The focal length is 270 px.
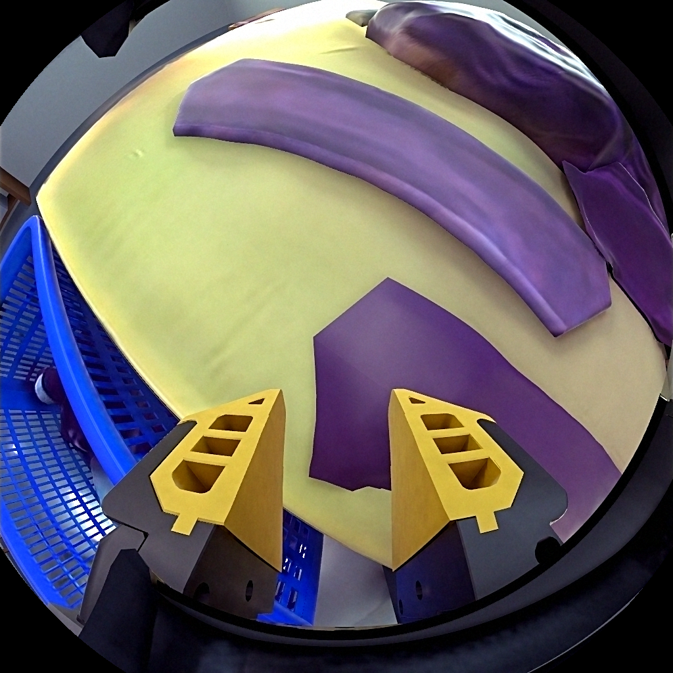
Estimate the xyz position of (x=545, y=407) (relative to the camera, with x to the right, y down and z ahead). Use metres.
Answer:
(0.149, 0.051, 0.150)

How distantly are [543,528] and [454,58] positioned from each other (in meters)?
0.36

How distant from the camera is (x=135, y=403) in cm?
23.1

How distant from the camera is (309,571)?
0.23m

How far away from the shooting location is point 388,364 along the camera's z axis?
0.495 feet

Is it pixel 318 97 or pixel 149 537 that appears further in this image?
pixel 318 97

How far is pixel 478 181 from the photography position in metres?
0.16

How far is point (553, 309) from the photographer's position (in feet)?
0.49

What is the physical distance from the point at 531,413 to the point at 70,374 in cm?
35.2

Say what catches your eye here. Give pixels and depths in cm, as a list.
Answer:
- light purple cloth strip [237, 110]: 17.4 cm
- blue plastic crate [85, 392]: 15.1 cm

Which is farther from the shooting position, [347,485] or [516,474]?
[347,485]

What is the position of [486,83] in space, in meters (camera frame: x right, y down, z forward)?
(0.159, -0.269, 0.169)

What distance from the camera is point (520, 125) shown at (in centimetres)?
18.6

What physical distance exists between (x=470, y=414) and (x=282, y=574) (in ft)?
0.86

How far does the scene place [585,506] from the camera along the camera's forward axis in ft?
0.44

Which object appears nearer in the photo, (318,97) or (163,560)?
(163,560)

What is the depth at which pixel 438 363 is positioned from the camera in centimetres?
15.1

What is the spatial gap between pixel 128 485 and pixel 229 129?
0.811 feet
